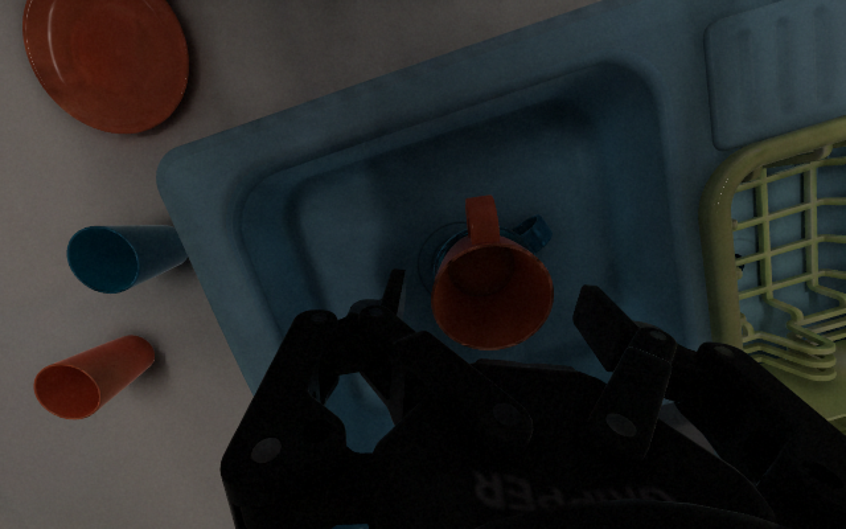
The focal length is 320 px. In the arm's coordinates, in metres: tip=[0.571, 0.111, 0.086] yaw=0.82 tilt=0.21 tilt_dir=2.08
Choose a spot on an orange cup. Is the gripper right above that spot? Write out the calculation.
Orange cup: at (505, 286)
Where the gripper would land: (477, 271)
Error right in the picture ≈ 0.018 m
Error up in the picture ≈ -0.008 m
Picture right, in the arm's axes = (cos(yaw), sin(yaw)) = (cos(0.82), sin(0.82)) = (0.682, 0.731)
Picture up, in the arm's axes = (-sin(yaw), cos(yaw)) = (-0.731, 0.682)
Move = error right × picture right + error up × picture up = 0.018 × (0.682, 0.731) + (-0.008) × (-0.731, 0.682) = (0.018, 0.008) m
New position = tip + move = (0.571, 0.111) + (0.018, 0.008) = (0.589, 0.119) m
Length of the move = √(0.018² + 0.008²) = 0.01970 m
Lined up (within 0.02 m)? 0.01970 < 0.02, so yes
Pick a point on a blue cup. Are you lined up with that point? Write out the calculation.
Blue cup: at (123, 270)
Where the gripper would land: (477, 271)
Error right in the picture ≈ -0.231 m
Error up in the picture ≈ -0.022 m
Picture right, in the arm's axes = (cos(yaw), sin(yaw)) = (cos(0.82), sin(0.82)) = (0.682, 0.731)
Picture up, in the arm's axes = (-sin(yaw), cos(yaw)) = (-0.731, 0.682)
Move = error right × picture right + error up × picture up = -0.231 × (0.682, 0.731) + (-0.022) × (-0.731, 0.682) = (-0.141, -0.184) m
New position = tip + move = (0.571, 0.111) + (-0.141, -0.184) = (0.430, -0.073) m
Length of the move = √((-0.141)² + (-0.184)²) = 0.232 m
Lined up (within 0.02 m)? 0.232 ≥ 0.02, so no
